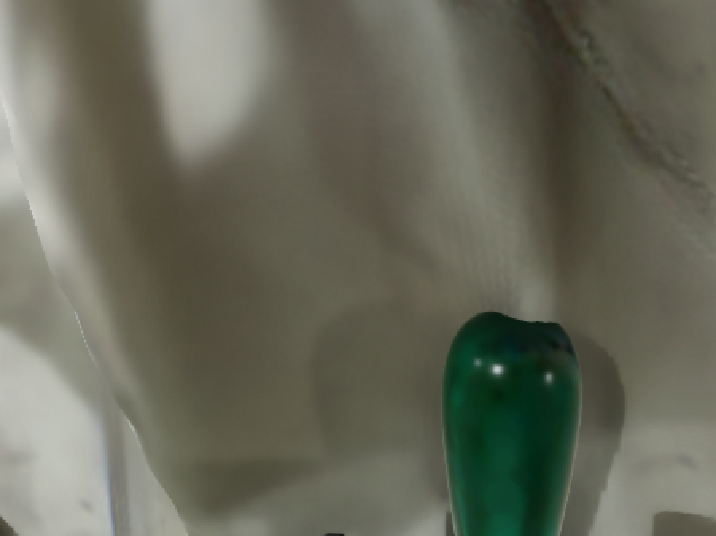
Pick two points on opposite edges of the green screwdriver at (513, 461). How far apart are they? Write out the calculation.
Physical span ≈ 1.9 cm
Opposite edges: (445, 461), (573, 461)
Span in pixels = 573 - 445 = 128 px
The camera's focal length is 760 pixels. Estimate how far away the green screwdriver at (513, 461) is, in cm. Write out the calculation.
Depth = focal length * physical span / span in pixels = 760 * 1.9 / 128 = 11.3 cm
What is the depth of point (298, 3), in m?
0.104
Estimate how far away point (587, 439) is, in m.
0.128
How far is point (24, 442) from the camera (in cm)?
14.0
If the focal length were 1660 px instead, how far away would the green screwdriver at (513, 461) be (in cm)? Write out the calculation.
Depth = focal length * physical span / span in pixels = 1660 * 1.9 / 128 = 24.6 cm
